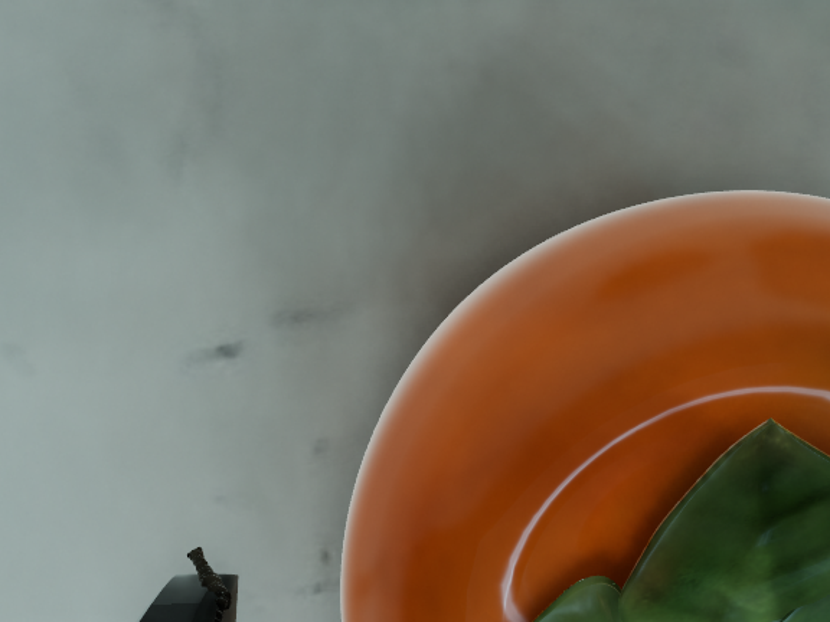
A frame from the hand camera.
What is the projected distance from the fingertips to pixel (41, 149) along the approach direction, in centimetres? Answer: Around 6.0 centimetres forward.
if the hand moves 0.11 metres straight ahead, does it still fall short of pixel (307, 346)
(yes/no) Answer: No
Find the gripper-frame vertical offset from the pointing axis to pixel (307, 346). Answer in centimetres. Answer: Move 1.5 centimetres up.
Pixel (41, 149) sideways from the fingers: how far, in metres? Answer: From here, 0.080 metres to the left.
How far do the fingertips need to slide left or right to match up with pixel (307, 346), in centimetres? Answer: Around 4.6 centimetres to the left.
